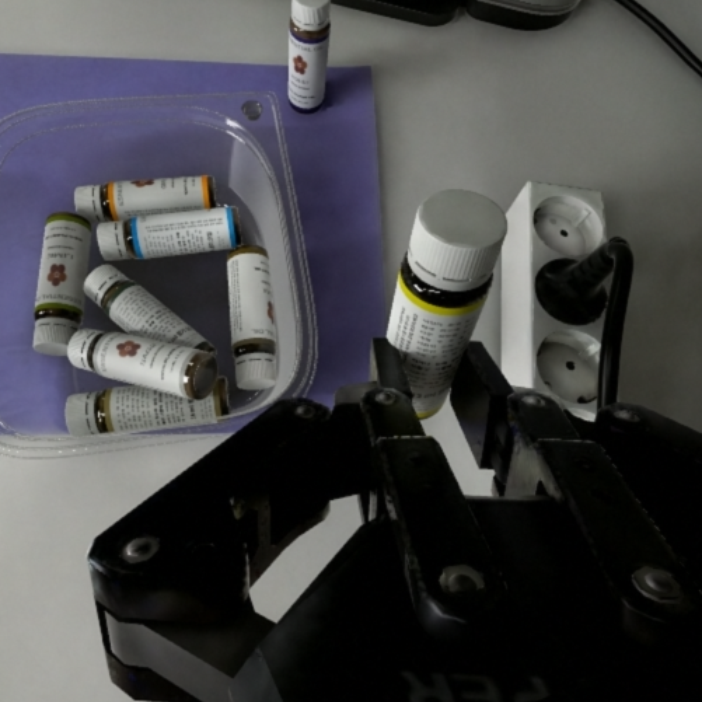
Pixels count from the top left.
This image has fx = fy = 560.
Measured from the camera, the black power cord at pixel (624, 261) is twenty-three centimetres away.
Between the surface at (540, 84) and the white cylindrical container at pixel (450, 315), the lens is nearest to the white cylindrical container at pixel (450, 315).
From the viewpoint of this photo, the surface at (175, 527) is nine centimetres away.
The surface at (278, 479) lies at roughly thirteen centimetres from the camera.
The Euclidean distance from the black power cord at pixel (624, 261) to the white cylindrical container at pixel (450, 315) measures twelve centimetres.
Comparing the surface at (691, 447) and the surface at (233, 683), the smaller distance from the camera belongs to the surface at (233, 683).
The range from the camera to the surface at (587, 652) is seven centimetres.
